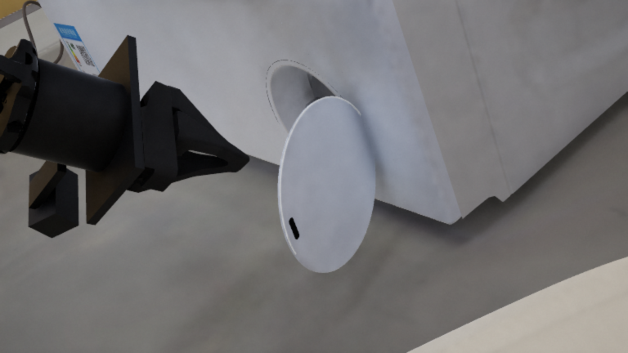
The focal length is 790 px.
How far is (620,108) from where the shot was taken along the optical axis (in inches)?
23.94

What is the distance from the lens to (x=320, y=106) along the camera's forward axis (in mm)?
476

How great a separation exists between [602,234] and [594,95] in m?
0.125

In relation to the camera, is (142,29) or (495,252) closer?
(495,252)

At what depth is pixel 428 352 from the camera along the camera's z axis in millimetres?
222

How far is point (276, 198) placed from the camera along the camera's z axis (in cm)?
67.9

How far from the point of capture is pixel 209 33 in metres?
0.612

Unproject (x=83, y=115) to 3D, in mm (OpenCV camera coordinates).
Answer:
(-132, -35, 453)

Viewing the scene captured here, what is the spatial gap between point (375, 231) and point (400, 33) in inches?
7.12

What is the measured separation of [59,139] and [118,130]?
0.111 ft

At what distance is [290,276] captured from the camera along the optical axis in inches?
22.66

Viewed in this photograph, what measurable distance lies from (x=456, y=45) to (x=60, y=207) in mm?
280

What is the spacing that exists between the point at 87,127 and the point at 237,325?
7.05 inches

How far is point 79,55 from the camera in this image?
0.906 m

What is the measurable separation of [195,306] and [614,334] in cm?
41.5

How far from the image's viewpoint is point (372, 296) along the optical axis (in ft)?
1.721

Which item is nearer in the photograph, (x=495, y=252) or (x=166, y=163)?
(x=166, y=163)

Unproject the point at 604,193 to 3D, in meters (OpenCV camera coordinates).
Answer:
(0.194, 0.011, 0.529)

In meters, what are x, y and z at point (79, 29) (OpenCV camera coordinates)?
(-0.251, -0.158, 0.848)

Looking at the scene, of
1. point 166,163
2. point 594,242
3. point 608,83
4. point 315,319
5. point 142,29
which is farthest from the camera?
point 142,29

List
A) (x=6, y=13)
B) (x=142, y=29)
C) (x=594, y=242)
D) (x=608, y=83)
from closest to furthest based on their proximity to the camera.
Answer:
(x=594, y=242) → (x=608, y=83) → (x=142, y=29) → (x=6, y=13)

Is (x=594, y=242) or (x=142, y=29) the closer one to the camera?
(x=594, y=242)

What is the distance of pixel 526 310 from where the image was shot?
0.741 feet
